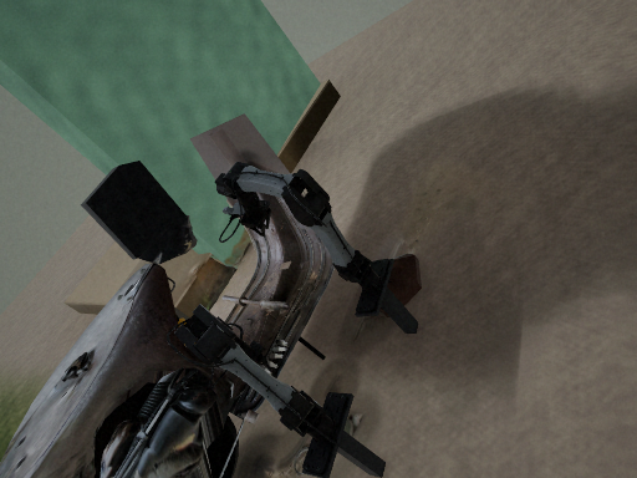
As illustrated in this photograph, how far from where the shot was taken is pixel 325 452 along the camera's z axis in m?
1.06

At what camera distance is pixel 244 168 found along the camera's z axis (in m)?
1.22

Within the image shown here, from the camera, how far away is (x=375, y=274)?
133.6 cm

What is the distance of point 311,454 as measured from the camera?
1081 millimetres

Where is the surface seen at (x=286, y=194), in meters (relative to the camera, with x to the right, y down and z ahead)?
(-0.079, -0.111, 1.085)

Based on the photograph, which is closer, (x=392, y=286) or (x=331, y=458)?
(x=331, y=458)

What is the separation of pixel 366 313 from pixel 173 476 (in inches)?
26.73

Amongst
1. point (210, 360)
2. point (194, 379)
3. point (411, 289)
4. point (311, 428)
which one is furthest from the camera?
point (411, 289)

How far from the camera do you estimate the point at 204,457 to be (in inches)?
46.70

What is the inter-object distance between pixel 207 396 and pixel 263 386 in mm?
314

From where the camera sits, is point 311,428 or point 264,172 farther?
point 264,172

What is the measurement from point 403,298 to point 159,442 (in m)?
0.91

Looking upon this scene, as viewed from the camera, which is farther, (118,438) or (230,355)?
(118,438)

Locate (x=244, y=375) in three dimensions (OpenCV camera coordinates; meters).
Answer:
(-0.174, 0.320, 1.016)

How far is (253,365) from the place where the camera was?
40.32 inches

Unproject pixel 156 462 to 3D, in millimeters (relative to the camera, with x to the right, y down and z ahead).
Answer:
(-418, 575, 1115)

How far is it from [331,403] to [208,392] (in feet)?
1.25

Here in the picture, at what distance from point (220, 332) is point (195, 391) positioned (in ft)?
1.24

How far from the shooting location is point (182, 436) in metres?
1.17

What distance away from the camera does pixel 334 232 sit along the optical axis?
1207mm

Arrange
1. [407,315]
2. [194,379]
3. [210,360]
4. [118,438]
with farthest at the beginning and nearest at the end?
[407,315] → [194,379] → [118,438] → [210,360]

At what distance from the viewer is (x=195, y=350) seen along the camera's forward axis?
0.99 metres

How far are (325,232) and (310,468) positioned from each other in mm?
594
